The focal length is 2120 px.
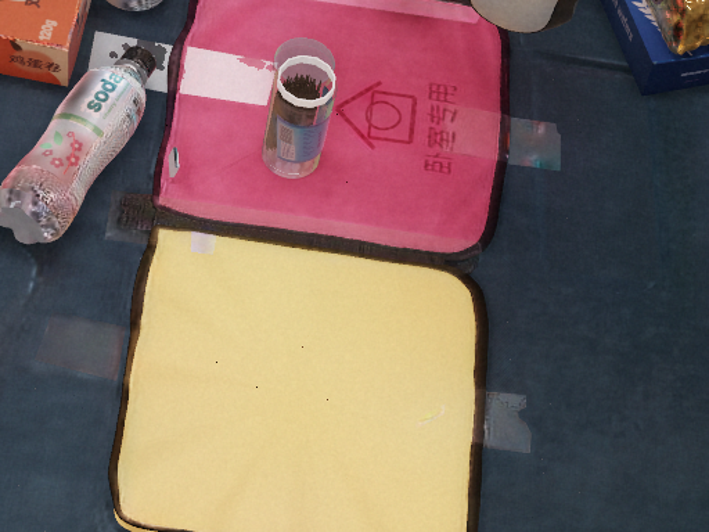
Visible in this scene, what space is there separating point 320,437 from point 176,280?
0.600ft

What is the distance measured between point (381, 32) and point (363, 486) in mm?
465

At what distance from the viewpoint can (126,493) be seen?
163.8cm

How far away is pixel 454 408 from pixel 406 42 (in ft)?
1.25

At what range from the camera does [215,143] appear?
1.84 metres

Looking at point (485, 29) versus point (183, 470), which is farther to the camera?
point (485, 29)

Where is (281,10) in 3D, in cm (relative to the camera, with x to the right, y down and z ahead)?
(-6.6, -23.2, 192.8)

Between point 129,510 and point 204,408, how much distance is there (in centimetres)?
11.1

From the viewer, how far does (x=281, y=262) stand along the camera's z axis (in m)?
1.78

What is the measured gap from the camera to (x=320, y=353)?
5.695ft

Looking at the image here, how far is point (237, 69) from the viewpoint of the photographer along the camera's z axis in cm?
188.3

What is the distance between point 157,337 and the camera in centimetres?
172.1

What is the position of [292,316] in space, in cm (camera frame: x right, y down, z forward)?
(-5.1, 4.2, 175.2)

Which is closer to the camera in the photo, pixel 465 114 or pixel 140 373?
pixel 140 373

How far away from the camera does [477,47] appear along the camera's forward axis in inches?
76.32

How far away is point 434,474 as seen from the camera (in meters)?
1.69

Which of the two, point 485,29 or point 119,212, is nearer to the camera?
point 119,212
